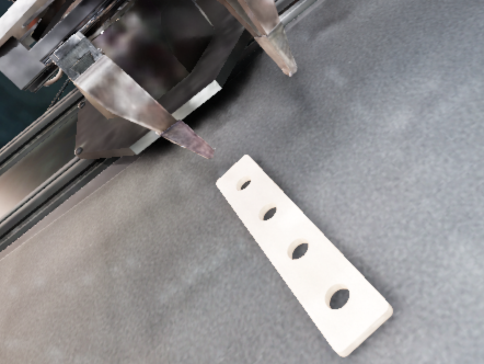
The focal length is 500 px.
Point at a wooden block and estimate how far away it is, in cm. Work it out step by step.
Pixel: (292, 230)
Endpoints: (278, 272), (320, 232)
Apparent size = sqrt((320 - 278)^2 + (272 - 232)^2) = 58 px
Real size ≈ 2.9 cm
Distance from the camera = focal length * real size / apparent size = 500 * 2.9 / 58 = 25.0 cm
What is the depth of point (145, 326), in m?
0.285
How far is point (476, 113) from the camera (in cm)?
24.6
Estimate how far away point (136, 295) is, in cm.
30.7
